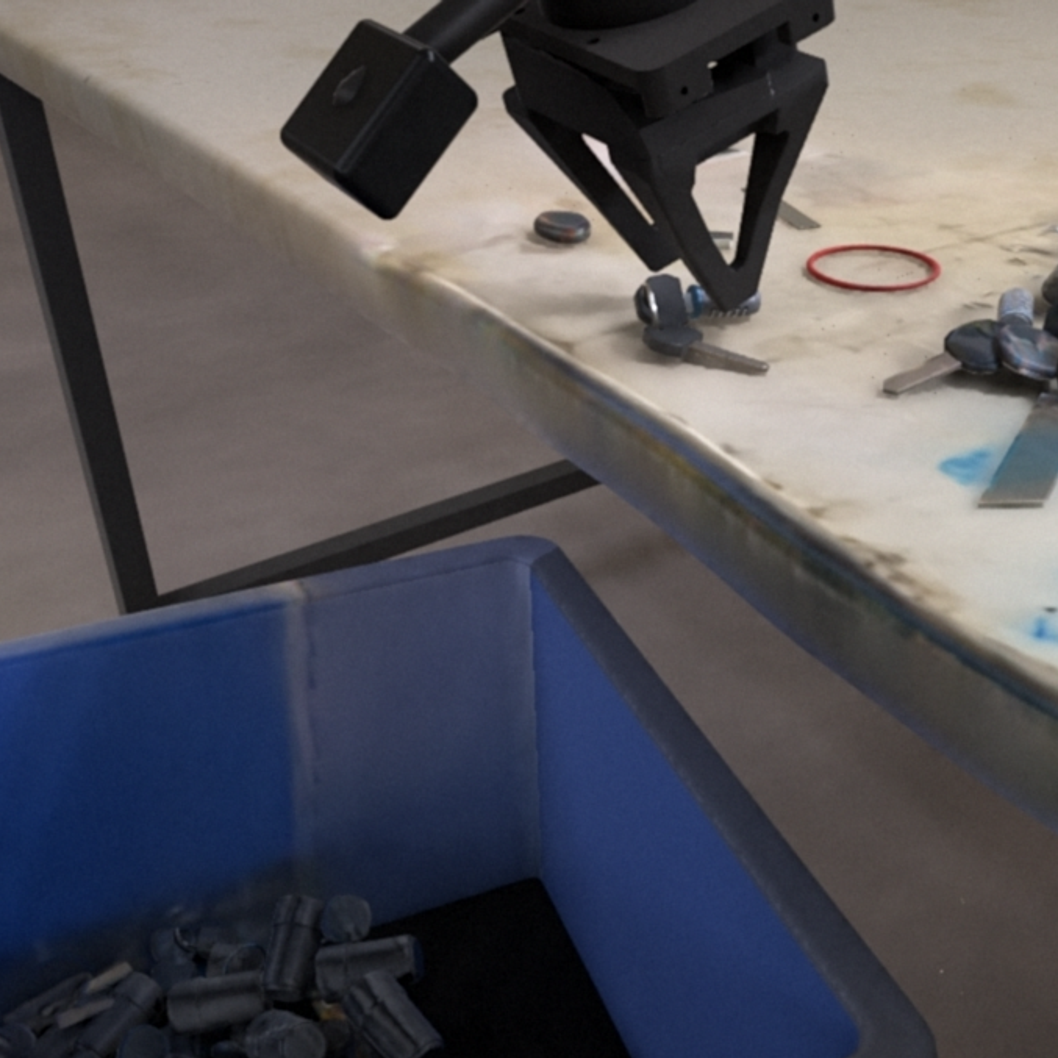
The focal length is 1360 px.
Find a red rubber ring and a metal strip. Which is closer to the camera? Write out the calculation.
Red rubber ring: at (835, 283), depth ≈ 48.6 cm
Metal strip: at (1047, 458), depth ≈ 37.3 cm
Compare the depths: 37.3 < 48.6
Closer: metal strip
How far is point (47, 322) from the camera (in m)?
1.25
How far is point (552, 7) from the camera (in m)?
0.38
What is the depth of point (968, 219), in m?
0.55
